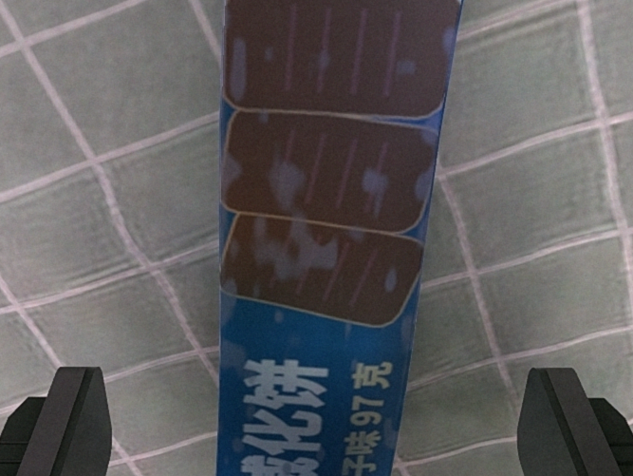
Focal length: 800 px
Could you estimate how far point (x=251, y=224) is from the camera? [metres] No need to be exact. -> Approx. 0.19 m
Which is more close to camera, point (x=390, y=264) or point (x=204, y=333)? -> Point (x=390, y=264)
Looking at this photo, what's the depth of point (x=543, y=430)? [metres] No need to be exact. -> Approx. 0.14 m
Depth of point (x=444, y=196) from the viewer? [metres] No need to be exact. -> Approx. 0.24 m
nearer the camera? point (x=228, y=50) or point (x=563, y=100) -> Point (x=228, y=50)
